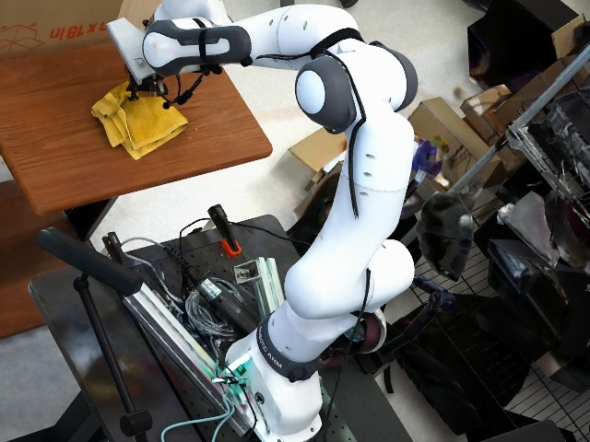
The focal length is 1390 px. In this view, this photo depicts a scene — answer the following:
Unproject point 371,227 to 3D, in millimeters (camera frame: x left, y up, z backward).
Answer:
(-123, -11, -2235)

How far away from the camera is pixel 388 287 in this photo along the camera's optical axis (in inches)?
91.74

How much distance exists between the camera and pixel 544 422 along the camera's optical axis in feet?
10.860

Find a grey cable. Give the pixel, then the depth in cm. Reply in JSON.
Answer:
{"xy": [200, 322], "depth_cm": 259.8}

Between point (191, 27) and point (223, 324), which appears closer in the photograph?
point (191, 27)

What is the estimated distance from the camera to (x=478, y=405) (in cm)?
378.7

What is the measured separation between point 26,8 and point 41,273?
0.850 m

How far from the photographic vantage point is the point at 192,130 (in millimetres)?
2863

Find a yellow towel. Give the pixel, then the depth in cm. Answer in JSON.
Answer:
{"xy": [144, 123], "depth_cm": 276.0}

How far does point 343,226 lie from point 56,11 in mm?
857

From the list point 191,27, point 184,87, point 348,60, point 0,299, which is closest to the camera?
point 348,60

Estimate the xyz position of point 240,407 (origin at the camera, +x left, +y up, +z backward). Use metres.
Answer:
(0.098, -0.334, -2.494)

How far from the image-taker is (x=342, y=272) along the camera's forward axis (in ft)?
7.369

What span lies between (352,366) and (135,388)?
1.598ft

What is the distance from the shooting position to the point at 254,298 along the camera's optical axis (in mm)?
2733

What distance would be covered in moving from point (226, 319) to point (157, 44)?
54.1 cm

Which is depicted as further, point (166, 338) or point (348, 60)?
point (166, 338)

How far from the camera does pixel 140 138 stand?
2.745m

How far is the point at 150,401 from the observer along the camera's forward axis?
2494mm
